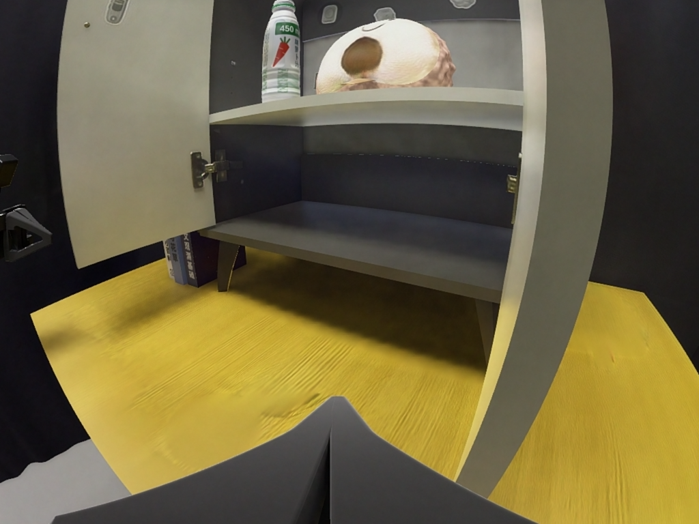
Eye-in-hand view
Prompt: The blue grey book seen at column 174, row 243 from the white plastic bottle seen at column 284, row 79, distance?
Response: They're about 377 millimetres apart.

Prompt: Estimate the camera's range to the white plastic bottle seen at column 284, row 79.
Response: 433 millimetres, roughly.

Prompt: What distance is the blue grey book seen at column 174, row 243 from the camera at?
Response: Roughly 569 millimetres from the viewpoint.

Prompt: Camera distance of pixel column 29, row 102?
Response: I'd say 540 millimetres.

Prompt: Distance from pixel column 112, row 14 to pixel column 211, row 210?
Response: Close to 371 millimetres.

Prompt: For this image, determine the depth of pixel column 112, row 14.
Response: Pixel column 112, row 14 sits about 255 millimetres away.

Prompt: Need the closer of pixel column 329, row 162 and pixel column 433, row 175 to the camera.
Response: Looks like pixel column 433, row 175.

